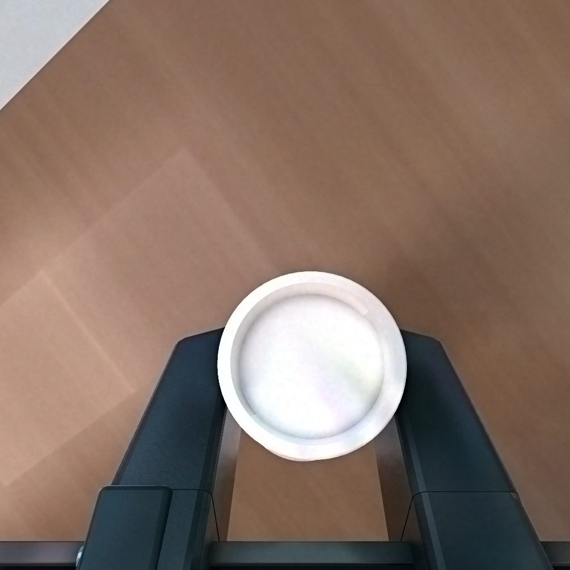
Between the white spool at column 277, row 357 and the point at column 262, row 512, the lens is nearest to the white spool at column 277, row 357.
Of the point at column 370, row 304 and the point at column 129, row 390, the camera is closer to the point at column 370, row 304.
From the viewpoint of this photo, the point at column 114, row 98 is 164 mm away.
